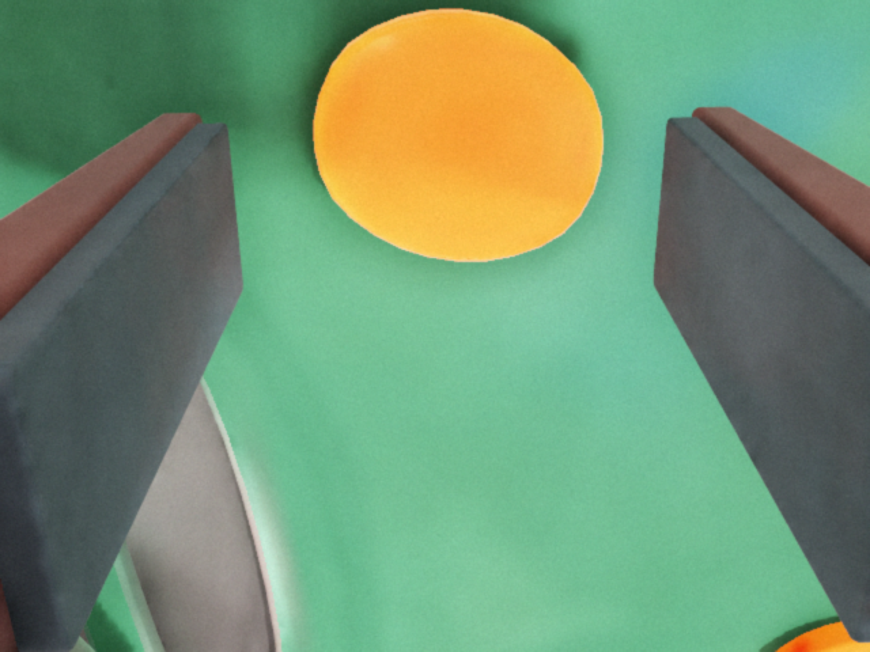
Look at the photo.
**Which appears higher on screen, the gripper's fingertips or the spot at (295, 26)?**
In the shot, the spot at (295, 26) appears higher than the gripper's fingertips.

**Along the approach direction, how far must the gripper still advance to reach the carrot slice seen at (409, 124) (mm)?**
About 22 millimeters along the axis.

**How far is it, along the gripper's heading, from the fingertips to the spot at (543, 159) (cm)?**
2.2 centimeters ahead.

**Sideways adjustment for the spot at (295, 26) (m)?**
0.020 meters to the left, roughly.

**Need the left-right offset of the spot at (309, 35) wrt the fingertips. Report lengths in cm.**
Roughly 1.8 centimeters to the left.

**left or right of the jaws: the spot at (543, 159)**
Right!

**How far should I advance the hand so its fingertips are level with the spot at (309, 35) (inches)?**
1.1 inches more.

